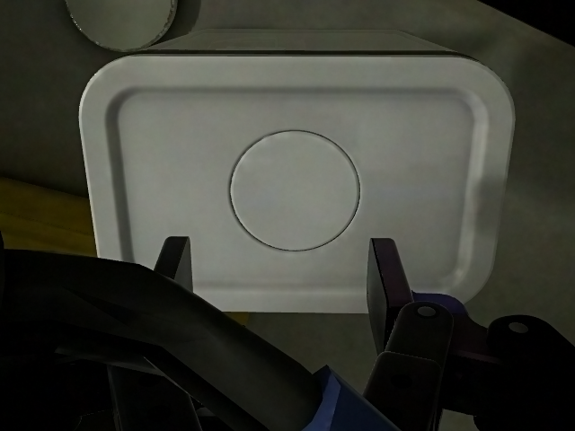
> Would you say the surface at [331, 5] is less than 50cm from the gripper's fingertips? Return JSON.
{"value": true}
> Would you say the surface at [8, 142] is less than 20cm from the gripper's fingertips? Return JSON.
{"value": false}
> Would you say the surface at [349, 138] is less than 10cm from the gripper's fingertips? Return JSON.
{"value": true}
